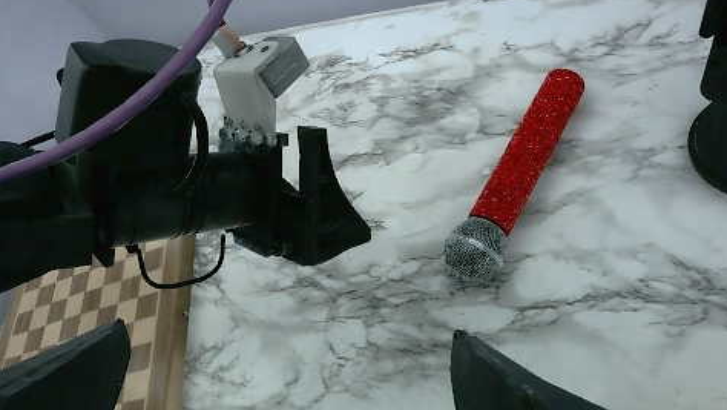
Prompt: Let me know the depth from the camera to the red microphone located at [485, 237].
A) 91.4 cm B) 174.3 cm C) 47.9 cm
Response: C)

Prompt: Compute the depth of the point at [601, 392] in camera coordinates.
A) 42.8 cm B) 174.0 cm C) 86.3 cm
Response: A)

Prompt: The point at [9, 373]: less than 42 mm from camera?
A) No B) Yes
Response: A)

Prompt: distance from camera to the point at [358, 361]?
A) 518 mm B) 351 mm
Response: A)

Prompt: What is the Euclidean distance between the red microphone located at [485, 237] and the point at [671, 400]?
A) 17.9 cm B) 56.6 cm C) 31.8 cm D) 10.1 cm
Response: A)

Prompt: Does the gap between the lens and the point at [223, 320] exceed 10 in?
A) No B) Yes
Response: B)

